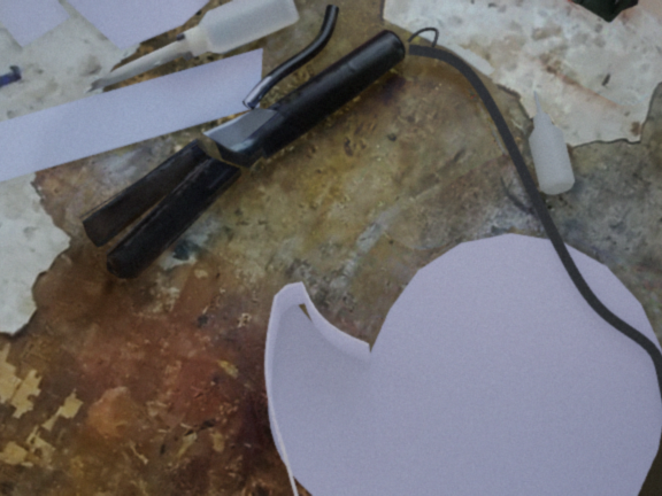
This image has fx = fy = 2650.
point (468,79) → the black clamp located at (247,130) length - 0.2 m.
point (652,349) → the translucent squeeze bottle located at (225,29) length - 0.4 m.
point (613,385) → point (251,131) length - 0.3 m.
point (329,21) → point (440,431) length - 0.3 m.
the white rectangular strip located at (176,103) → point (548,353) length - 0.3 m.
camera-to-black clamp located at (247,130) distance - 2.0 m.
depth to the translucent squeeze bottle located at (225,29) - 2.0 m.
